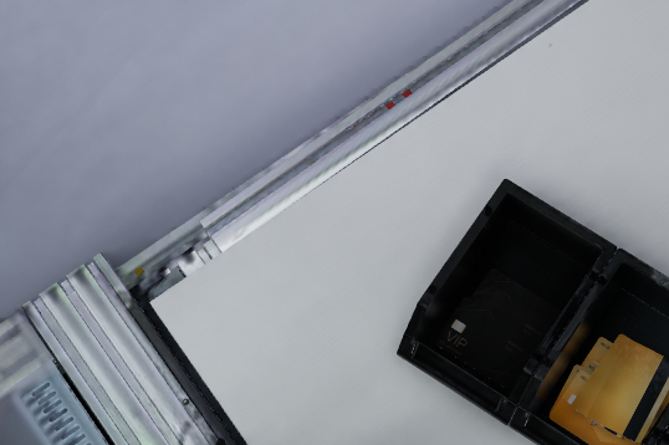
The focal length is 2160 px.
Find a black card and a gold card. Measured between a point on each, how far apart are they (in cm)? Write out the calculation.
Black card: at (488, 353), depth ≈ 197.3 cm
Gold card: at (629, 412), depth ≈ 194.1 cm
Difference in the image plane ≈ 13.5 cm
Depth difference = 197.3 - 194.1 = 3.2 cm
Total distance = √(difference in the image plane² + depth difference²) = √(13.5² + 3.2²) = 13.9 cm
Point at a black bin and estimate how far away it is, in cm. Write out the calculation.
Location: (536, 245)
Edge pixels: (448, 387), (558, 210)
Span in pixels = √((558 - 448)² + (387 - 210)²) = 208 px
Actual span ≈ 18.7 cm
Depth = focal length · actual span / span in pixels = 2160 · 18.7 / 208 = 194.2 cm
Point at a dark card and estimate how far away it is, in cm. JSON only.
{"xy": [535, 326], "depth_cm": 198.1}
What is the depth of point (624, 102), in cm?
206.2
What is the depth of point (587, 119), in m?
2.06
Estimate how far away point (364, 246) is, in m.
2.02
